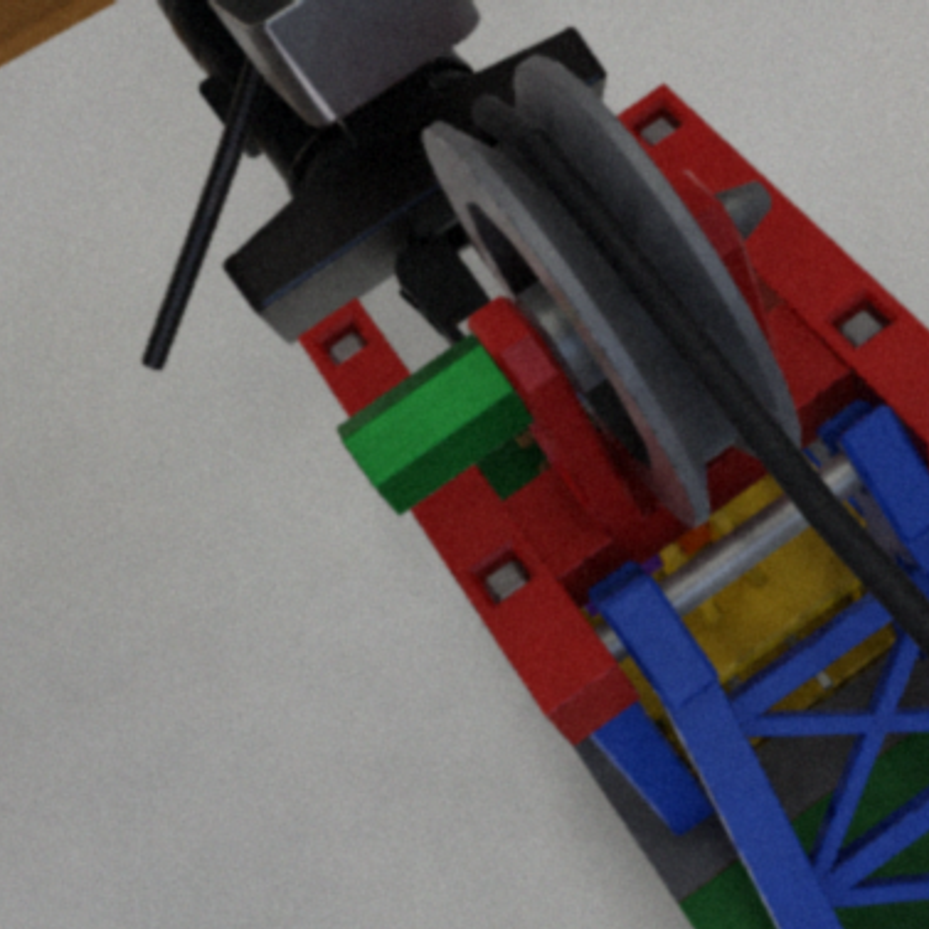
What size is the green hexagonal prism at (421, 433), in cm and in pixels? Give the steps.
Physical size ~ 2.4 cm
Endpoints: (364, 473), (504, 376)
Size in the image = sqrt((504 - 364)**2 + (473 - 376)**2) = 170 px
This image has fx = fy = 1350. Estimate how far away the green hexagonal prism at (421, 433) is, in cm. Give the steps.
Distance from the camera = focal length * physical size / size in the image = 1350 * 2.4 / 170 = 19.1 cm
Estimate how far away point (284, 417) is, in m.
0.499
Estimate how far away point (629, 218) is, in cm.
16.8
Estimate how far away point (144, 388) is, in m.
0.526
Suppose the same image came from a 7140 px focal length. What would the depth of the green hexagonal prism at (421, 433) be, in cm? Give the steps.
Distance from the camera = focal length * physical size / size in the image = 7140 * 2.4 / 170 = 100.8 cm
